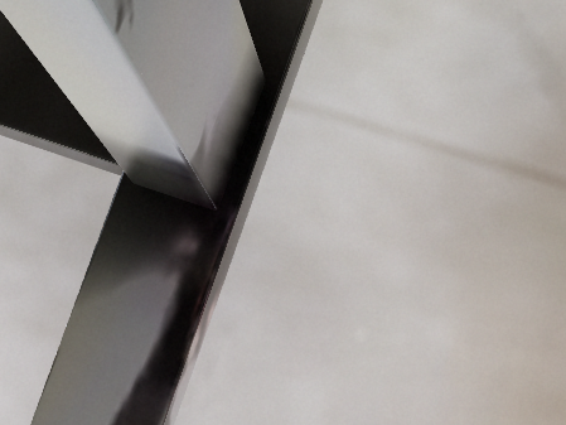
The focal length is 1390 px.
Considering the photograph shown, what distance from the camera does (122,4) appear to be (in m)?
0.51

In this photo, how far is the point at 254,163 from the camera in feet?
2.50

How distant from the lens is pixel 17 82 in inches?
31.14

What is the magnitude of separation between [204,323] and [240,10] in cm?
18.0

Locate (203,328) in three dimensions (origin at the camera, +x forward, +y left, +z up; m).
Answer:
(0.759, 0.043, -0.063)

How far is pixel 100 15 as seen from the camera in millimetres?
493

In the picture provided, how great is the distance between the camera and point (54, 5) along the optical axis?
19.69 inches

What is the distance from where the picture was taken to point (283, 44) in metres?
0.78

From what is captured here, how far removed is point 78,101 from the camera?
0.63 metres

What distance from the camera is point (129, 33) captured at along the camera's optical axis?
52.6 cm

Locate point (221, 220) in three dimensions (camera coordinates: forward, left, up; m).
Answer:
(0.755, 0.034, -0.004)

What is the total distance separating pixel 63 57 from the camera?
56.4cm

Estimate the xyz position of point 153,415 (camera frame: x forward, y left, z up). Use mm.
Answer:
(732, 69, -108)
